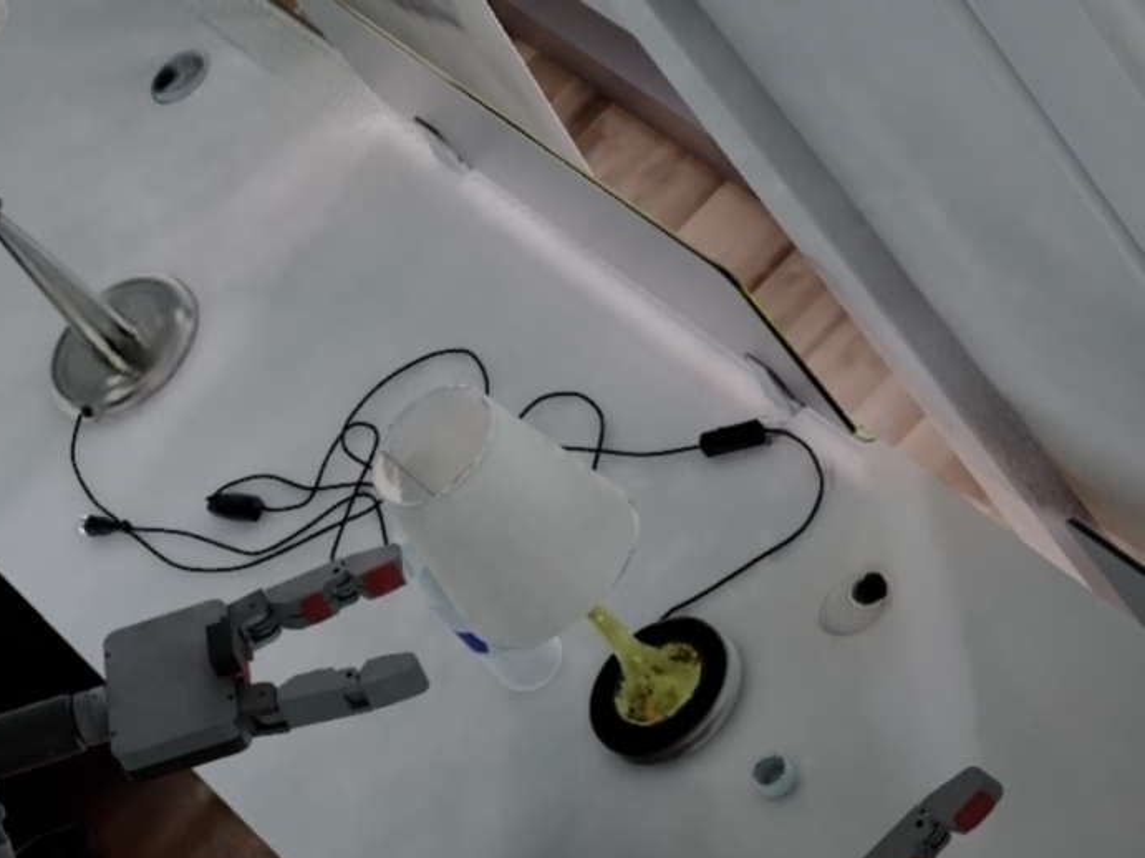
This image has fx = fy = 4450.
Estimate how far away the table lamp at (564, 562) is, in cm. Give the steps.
Real span ≈ 16.1 cm
Edges: (494, 645), (626, 492)
Span in the image = sqrt((626 - 494)^2 + (645 - 492)^2) = 202 px
Depth = focal length * real span / span in the image = 4450 * 16.1 / 202 = 354.7 cm
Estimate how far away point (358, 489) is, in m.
4.022
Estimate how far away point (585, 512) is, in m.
3.478
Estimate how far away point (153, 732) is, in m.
3.712
